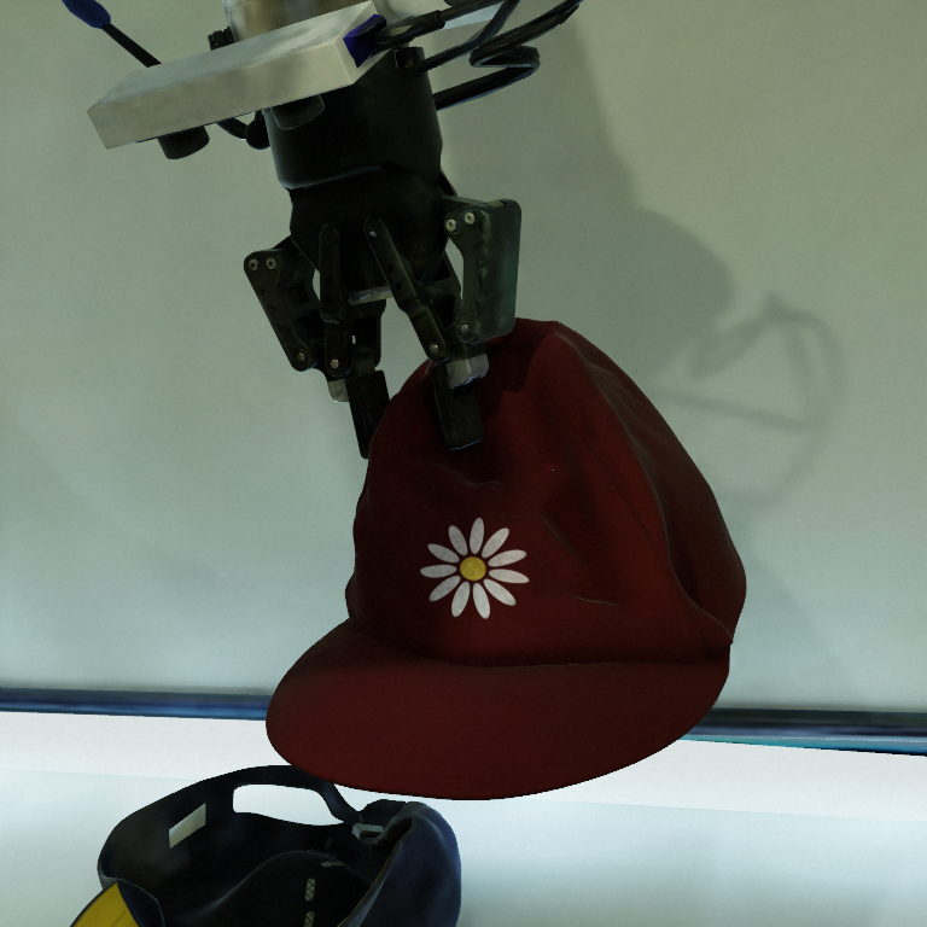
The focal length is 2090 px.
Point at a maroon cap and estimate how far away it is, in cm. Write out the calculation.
Position in the image: (571, 578)
Edges: (354, 518), (730, 662)
Span in the image = √((730 - 354)² + (662 - 518)²) = 403 px
Actual span ≈ 17.3 cm
Distance from the camera = focal length · actual span / span in the image = 2090 · 17.3 / 403 = 89.7 cm
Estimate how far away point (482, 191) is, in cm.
118.0
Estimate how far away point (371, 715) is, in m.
0.834
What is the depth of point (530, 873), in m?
1.154
